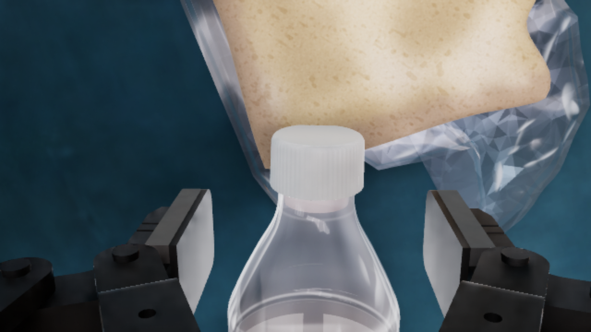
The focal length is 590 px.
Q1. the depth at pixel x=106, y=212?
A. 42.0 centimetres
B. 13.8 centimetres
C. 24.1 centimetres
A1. C. 24.1 centimetres

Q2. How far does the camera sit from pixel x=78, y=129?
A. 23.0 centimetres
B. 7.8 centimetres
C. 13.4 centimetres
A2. A. 23.0 centimetres

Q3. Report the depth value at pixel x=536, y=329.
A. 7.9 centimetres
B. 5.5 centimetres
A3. A. 7.9 centimetres

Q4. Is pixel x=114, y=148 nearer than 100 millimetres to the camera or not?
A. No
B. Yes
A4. A. No

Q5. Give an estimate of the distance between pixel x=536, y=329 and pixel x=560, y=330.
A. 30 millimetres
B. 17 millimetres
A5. A. 30 millimetres

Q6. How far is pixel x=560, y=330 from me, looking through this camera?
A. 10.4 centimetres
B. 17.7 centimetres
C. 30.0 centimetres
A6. A. 10.4 centimetres

